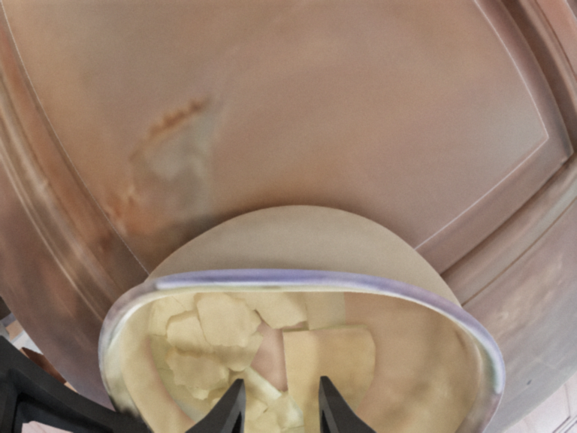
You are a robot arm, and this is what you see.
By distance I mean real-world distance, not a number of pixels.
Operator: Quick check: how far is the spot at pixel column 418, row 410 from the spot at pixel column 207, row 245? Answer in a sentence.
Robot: The spot at pixel column 418, row 410 and the spot at pixel column 207, row 245 sit about 0.142 meters from each other.
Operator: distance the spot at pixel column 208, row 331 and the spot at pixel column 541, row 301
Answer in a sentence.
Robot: Between the spot at pixel column 208, row 331 and the spot at pixel column 541, row 301, the distance is 0.194 meters.
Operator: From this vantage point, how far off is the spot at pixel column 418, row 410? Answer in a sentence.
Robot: The camera sees the spot at pixel column 418, row 410 at a depth of 0.125 meters.
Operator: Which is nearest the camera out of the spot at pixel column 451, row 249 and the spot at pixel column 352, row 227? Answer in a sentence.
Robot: In this photo, of the spot at pixel column 451, row 249 and the spot at pixel column 352, row 227, the one closer to the camera is the spot at pixel column 352, row 227.
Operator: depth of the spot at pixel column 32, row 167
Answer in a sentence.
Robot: As far as I can tell, the spot at pixel column 32, row 167 is 0.124 meters from the camera.
